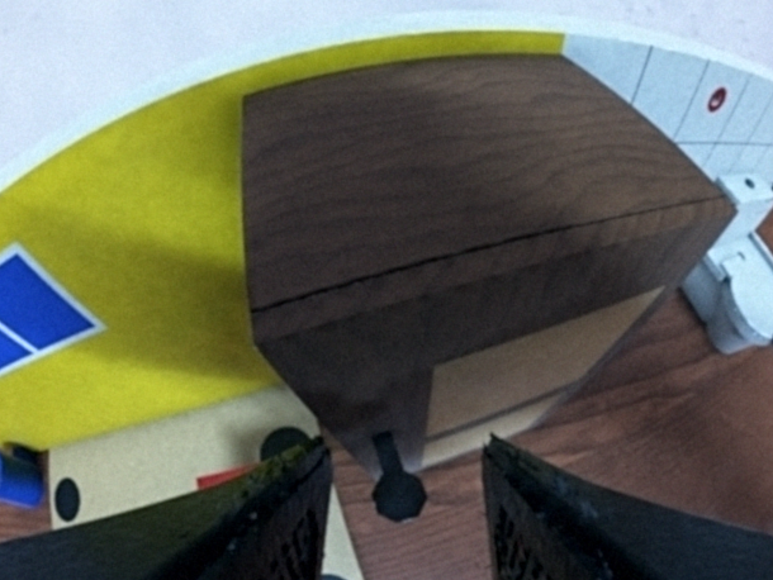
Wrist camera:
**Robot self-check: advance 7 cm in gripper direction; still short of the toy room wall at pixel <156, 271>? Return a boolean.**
false

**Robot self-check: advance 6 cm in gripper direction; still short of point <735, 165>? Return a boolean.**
true

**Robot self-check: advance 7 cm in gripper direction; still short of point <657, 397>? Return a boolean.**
true

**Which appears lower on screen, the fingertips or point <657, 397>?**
the fingertips

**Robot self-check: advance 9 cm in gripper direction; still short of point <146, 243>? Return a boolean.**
false

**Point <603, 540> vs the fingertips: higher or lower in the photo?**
lower

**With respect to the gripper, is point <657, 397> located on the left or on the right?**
right

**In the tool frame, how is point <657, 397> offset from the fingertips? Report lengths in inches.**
right by 6.9 in, then down by 2.4 in, then forward by 5.2 in

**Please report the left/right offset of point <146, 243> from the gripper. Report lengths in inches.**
left by 3.6 in

